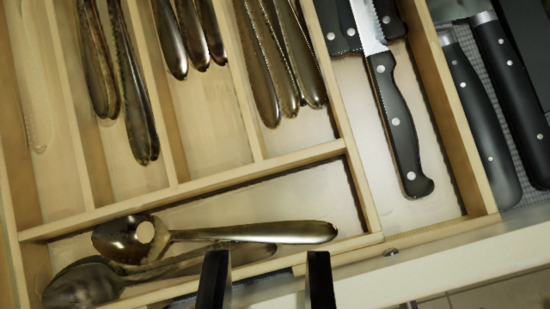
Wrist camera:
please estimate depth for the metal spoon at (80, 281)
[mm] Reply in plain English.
I'd estimate 328 millimetres.
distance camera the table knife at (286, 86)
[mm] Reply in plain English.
Estimated at 328 millimetres.
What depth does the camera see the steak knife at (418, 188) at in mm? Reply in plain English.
Approximately 313 millimetres.
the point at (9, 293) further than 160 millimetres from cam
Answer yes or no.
yes
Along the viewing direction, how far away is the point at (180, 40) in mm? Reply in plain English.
About 341 millimetres.
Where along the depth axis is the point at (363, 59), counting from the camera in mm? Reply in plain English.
That's 340 millimetres.
